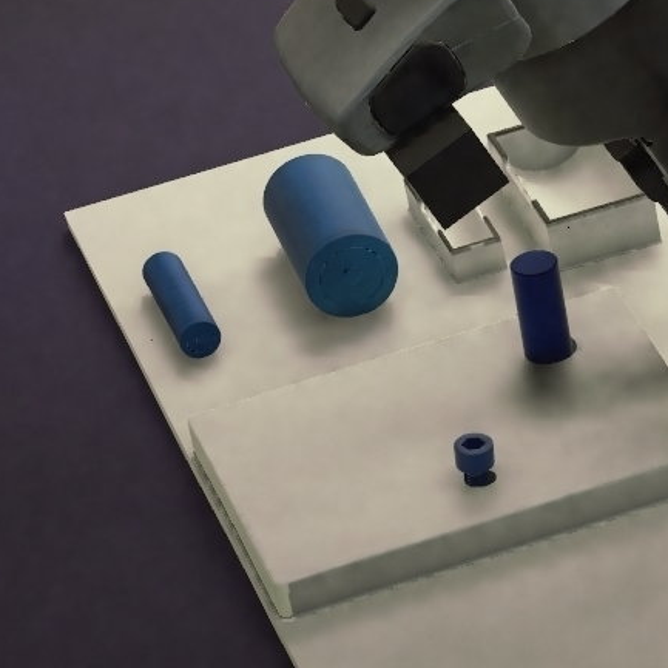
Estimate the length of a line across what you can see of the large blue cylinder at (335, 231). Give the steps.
True size: about 3.3 cm
Edge pixels: (288, 257), (373, 212)
Size in the image = sqrt((373 - 288)^2 + (257 - 212)^2) = 96 px
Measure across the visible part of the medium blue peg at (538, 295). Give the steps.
True size: about 3.8 cm
Edge pixels: (531, 251), (550, 363)
Size in the image = sqrt((550 - 531)^2 + (363 - 251)^2) = 114 px
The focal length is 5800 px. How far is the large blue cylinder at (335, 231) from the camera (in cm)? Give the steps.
Depth = focal length * true size / size in the image = 5800 * 3.3 / 96 = 199.4 cm
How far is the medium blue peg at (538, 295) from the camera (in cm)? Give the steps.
Depth = focal length * true size / size in the image = 5800 * 3.8 / 114 = 193.3 cm
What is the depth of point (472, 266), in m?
1.974
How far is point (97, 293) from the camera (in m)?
2.015
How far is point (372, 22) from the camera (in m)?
1.770
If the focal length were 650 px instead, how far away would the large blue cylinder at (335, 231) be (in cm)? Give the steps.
Depth = focal length * true size / size in the image = 650 * 3.3 / 96 = 22.3 cm
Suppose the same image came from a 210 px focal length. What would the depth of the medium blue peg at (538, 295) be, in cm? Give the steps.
Depth = focal length * true size / size in the image = 210 * 3.8 / 114 = 7.0 cm
